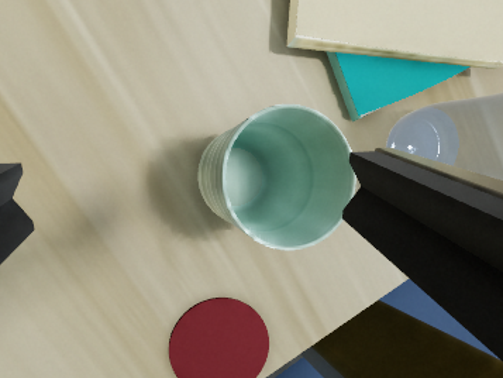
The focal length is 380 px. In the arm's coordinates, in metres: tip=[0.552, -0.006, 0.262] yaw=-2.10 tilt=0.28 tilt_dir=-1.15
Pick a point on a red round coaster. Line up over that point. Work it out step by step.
Red round coaster: pixel (230, 334)
Where the gripper would land: (149, 174)
Gap right in the picture ≈ 0.063 m
Gap up in the picture ≈ -0.143 m
Picture right, in the arm's axes = (cos(yaw), sin(yaw)) = (cos(-2.10), sin(-2.10)) = (-0.505, -0.863)
Picture up, in the arm's axes = (-sin(yaw), cos(yaw)) = (0.863, -0.505)
Move = gap right × picture right + gap up × picture up = 0.063 × (-0.505, -0.863) + (-0.143) × (0.863, -0.505) = (-0.155, 0.018) m
Goal = tip + move = (0.552, -0.006) + (-0.155, 0.018) = (0.397, 0.012) m
Distance to move = √((-0.155)² + 0.018²) = 0.156 m
Lined up before the move (within 0.02 m)? 0.156 ≥ 0.02, so no
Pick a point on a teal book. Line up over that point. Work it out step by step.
Teal book: pixel (362, 93)
Where the gripper would land: (149, 174)
Gap right in the picture ≈ 0.177 m
Gap up in the picture ≈ 0.060 m
Picture right, in the arm's axes = (cos(yaw), sin(yaw)) = (cos(-2.10), sin(-2.10)) = (-0.505, -0.863)
Picture up, in the arm's axes = (-sin(yaw), cos(yaw)) = (0.863, -0.505)
Move = gap right × picture right + gap up × picture up = 0.177 × (-0.505, -0.863) + 0.060 × (0.863, -0.505) = (-0.038, -0.183) m
Goal = tip + move = (0.552, -0.006) + (-0.038, -0.183) = (0.514, -0.189) m
Distance to move = √((-0.038)² + (-0.183)²) = 0.187 m
Lined up before the move (within 0.02 m)? 0.187 ≥ 0.02, so no
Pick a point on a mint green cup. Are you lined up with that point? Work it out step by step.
Mint green cup: pixel (252, 179)
Where the gripper would land: (149, 174)
Gap right in the picture ≈ 0.086 m
Gap up in the picture ≈ -0.008 m
Picture right, in the arm's axes = (cos(yaw), sin(yaw)) = (cos(-2.10), sin(-2.10)) = (-0.505, -0.863)
Picture up, in the arm's axes = (-sin(yaw), cos(yaw)) = (0.863, -0.505)
Move = gap right × picture right + gap up × picture up = 0.086 × (-0.505, -0.863) + (-0.008) × (0.863, -0.505) = (-0.050, -0.070) m
Goal = tip + move = (0.552, -0.006) + (-0.050, -0.070) = (0.502, -0.076) m
Distance to move = √((-0.050)² + (-0.070)²) = 0.086 m
Lined up (within 0.02 m)? 0.086 ≥ 0.02, so no
